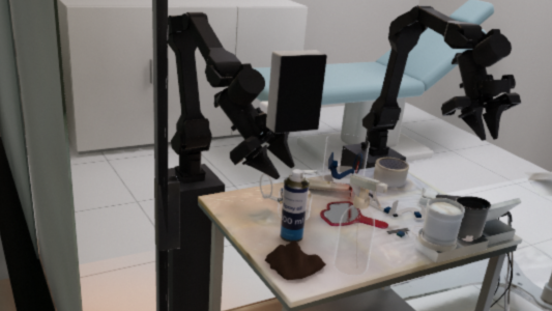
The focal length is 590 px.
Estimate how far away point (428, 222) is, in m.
1.249
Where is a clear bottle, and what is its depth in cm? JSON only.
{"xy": [359, 238], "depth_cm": 113.9}
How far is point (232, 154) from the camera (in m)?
1.173
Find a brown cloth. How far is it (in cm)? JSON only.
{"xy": [300, 267], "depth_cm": 115.5}
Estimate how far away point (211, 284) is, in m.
1.491
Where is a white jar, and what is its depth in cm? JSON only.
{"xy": [447, 226], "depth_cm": 122.6}
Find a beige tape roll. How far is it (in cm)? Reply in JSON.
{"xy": [393, 176], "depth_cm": 156.7}
